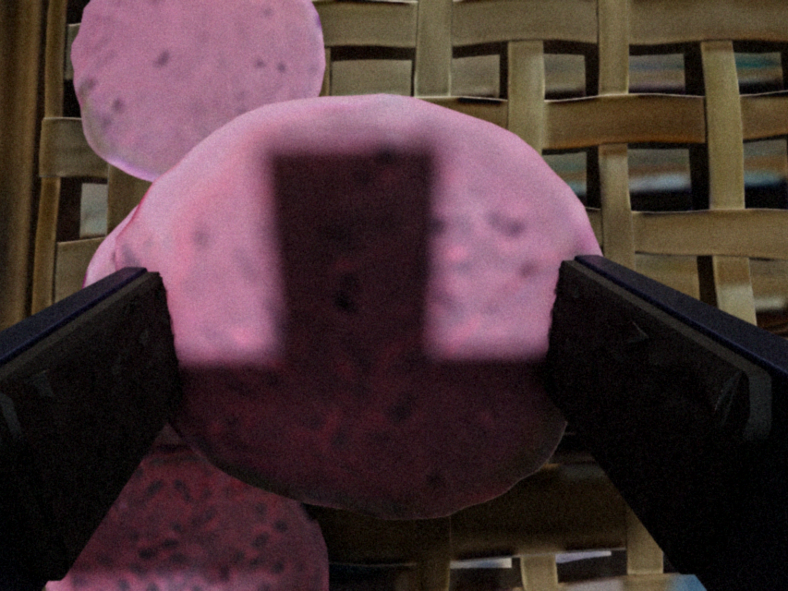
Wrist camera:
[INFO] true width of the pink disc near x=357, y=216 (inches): 3.0
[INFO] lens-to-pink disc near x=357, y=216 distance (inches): 2.7
